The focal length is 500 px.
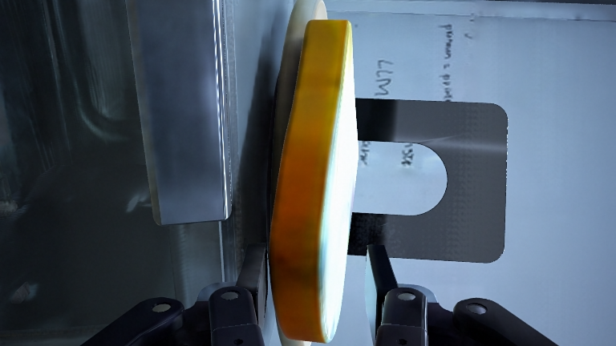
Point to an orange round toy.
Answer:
(316, 235)

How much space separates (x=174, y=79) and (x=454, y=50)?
1203 mm

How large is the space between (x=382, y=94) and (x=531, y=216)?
0.426m

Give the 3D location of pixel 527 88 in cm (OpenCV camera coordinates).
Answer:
(51.6, -19.9, 117.2)

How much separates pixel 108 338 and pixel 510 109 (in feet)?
3.836

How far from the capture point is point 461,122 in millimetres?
371

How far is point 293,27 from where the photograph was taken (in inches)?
9.81

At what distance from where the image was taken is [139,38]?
0.111 m

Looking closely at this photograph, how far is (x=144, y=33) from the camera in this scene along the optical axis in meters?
0.111

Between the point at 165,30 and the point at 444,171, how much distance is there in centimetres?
104.7

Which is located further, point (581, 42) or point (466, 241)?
point (581, 42)

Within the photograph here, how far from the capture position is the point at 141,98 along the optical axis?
4.64 inches

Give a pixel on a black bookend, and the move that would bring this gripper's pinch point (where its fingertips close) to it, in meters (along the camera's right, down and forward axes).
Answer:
[473, 145], offset (0.120, -0.057, 0.180)

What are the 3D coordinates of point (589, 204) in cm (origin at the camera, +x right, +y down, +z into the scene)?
(59.9, 6.8, 106.2)

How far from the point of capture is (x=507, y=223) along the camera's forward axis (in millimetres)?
1054

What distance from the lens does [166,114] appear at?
0.394ft

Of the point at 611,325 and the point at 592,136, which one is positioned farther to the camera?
the point at 592,136

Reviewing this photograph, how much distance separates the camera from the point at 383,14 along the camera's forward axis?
126.8 cm

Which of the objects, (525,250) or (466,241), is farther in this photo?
(525,250)
